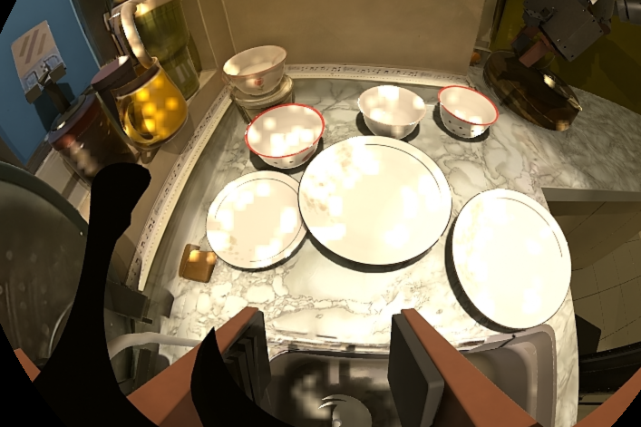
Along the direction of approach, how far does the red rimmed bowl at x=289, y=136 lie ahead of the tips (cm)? approximately 33.5cm
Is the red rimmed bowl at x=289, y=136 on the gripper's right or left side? left
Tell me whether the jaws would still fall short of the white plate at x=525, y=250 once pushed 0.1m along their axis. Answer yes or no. yes
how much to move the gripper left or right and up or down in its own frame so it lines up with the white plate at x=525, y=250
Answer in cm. right 26.4cm and down 2.3cm
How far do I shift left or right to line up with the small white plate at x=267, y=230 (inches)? left 3.6in
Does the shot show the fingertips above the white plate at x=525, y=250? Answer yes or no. no
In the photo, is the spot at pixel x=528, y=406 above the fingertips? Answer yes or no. no
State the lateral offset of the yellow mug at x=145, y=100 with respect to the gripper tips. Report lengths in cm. left 21.8cm
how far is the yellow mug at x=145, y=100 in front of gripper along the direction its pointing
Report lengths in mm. approximately 138mm
